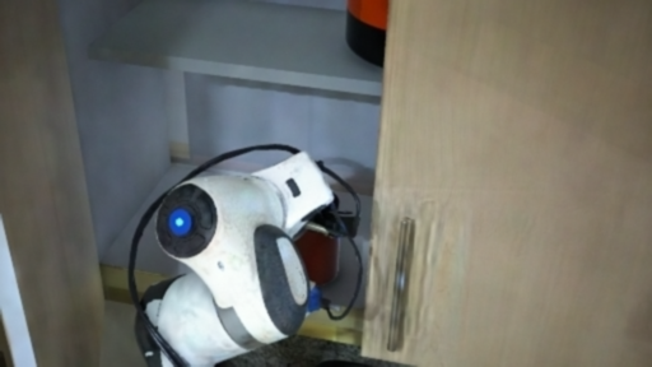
Q: From where the camera stands, is pixel x=223, y=245 or pixel x=343, y=103 closer? Answer in a sentence.
A: Pixel x=223, y=245 is closest.
Q: Estimate the distance between the camera and pixel x=355, y=144. Tell me briefly.
A: Maybe 124.0 centimetres.
Q: From the camera's point of view, is pixel x=471, y=256 more than 200 centimetres away? Answer yes or no.
A: No
Q: Estimate the distance between the camera and pixel x=383, y=362. Tell me briefly.
A: Approximately 148.3 centimetres.
Q: What's the distance to pixel x=61, y=24 from the camera position? Tell me briefly.
A: 92.6 centimetres.
Q: Estimate the distance between the camera and pixel x=530, y=57. Tell me briefly.
A: Close to 80.0 centimetres.
